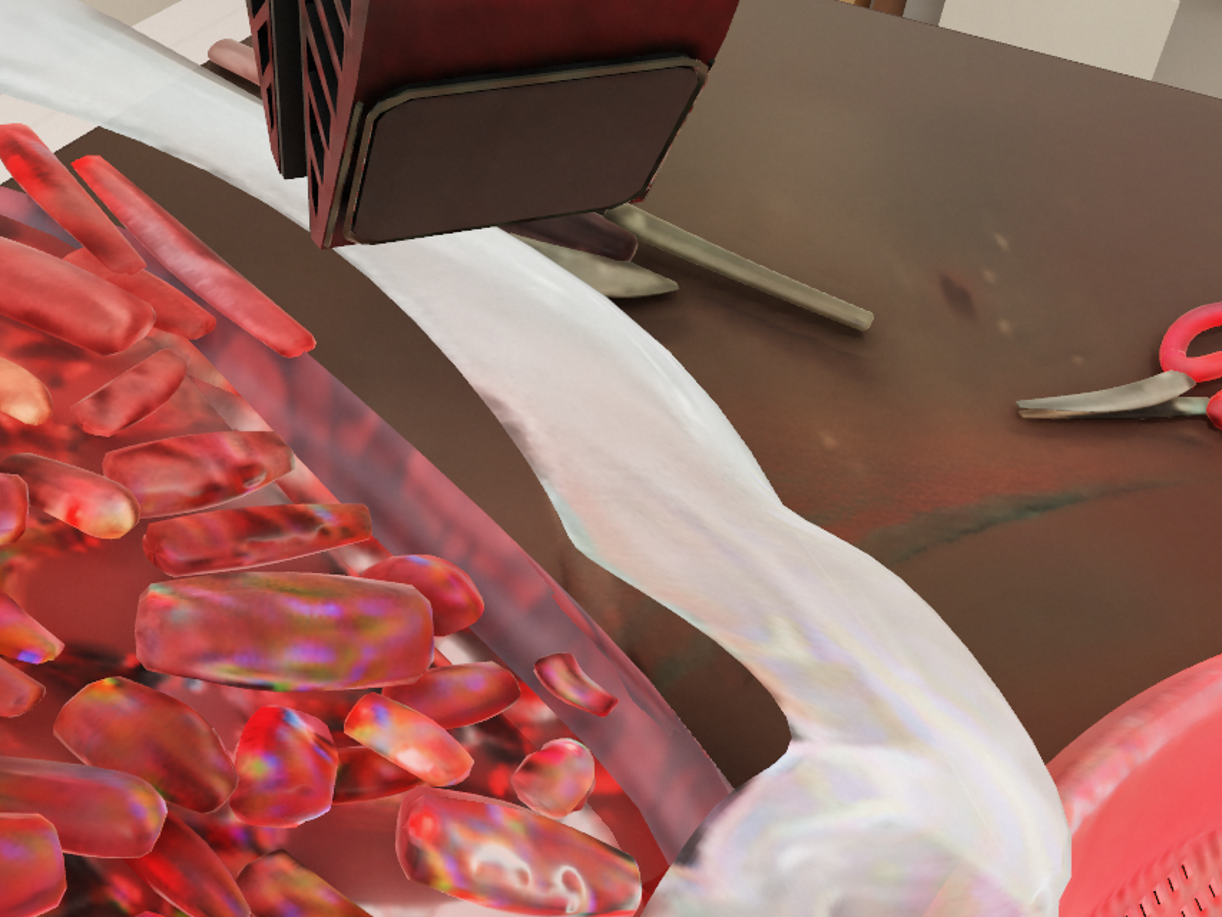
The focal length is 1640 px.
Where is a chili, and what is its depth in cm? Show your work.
Pixel: (547, 883)
Endpoints: (396, 826), (641, 896)
Apparent size = sqrt((641 - 396)^2 + (896 - 826)^2) = 255 px
Physical size ≈ 3.6 cm
Distance from the camera = focal length * physical size / apparent size = 1640 * 3.6 / 255 = 23.2 cm
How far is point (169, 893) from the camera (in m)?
0.213
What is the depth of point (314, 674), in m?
0.230
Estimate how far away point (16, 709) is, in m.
0.224
